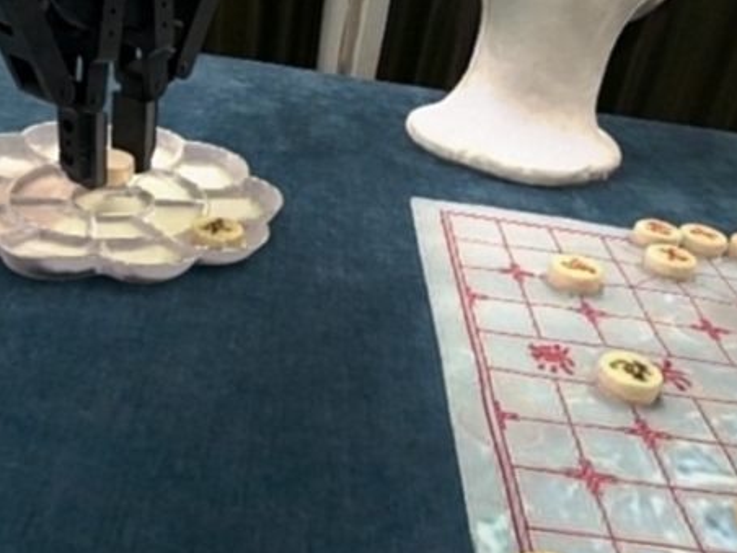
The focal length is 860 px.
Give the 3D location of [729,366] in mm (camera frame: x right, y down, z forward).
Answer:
(157, 40, 391)

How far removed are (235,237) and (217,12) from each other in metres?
0.416

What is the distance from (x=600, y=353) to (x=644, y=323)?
0.044 m

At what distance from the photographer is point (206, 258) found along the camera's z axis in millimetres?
387

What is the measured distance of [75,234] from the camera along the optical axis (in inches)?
15.47

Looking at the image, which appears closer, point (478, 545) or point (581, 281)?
point (478, 545)

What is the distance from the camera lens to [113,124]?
1.375 ft

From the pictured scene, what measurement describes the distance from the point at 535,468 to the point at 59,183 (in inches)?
11.10

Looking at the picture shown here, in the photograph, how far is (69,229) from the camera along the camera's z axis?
396 millimetres

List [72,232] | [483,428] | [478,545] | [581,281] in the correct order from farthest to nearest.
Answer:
[581,281]
[72,232]
[483,428]
[478,545]

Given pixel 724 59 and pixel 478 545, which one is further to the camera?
pixel 724 59

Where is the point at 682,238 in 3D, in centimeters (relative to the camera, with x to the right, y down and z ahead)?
(17.1, -2.0, 49.2)

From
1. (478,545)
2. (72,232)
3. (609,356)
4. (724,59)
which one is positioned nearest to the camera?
(478,545)

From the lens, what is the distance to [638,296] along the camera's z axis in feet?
1.423

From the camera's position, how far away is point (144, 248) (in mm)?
391

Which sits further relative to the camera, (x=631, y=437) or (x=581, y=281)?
(x=581, y=281)

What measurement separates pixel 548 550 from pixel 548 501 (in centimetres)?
2.3

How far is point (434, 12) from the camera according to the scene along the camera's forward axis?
0.749 metres

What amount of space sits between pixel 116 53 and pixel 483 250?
8.06 inches

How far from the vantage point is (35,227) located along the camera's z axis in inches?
15.00

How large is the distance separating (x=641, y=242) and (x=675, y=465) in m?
0.191

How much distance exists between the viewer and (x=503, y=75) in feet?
1.839

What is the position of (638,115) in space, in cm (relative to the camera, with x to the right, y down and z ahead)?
(24.8, -14.8, 83.5)
